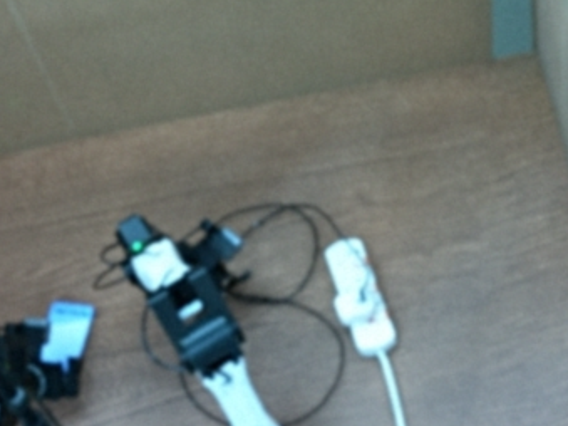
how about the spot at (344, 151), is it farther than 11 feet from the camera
No
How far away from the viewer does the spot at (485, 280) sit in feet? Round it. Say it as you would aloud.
Eight feet
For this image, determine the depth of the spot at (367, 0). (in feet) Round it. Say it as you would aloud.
Eight feet
